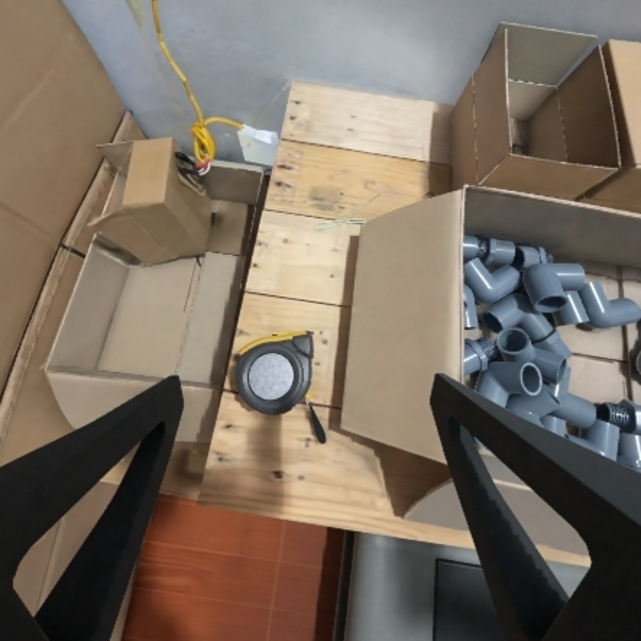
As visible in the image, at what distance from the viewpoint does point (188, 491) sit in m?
0.47

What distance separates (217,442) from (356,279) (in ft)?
0.64

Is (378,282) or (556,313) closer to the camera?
(378,282)

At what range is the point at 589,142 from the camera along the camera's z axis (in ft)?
0.91

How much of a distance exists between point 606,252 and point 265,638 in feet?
3.20

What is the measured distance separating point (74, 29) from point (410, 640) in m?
1.01

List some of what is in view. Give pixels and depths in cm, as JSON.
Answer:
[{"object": "blue-gray pipe elbow", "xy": [515, 381], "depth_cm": 26.9}, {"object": "tilted brown carton", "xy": [152, 226], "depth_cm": 40.1}]

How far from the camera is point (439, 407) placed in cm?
11.5

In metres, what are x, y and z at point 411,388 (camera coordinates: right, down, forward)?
(0.067, 0.043, 0.241)

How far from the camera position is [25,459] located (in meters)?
0.07

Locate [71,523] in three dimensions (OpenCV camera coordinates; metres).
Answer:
(-0.391, 0.301, 0.550)

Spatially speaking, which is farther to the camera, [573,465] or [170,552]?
[170,552]

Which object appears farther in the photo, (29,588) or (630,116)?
(29,588)

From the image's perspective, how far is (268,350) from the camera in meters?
0.28

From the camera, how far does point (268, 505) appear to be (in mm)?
297

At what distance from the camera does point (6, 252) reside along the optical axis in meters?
0.32

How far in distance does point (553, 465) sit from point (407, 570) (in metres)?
0.70

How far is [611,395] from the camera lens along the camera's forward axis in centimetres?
31.9
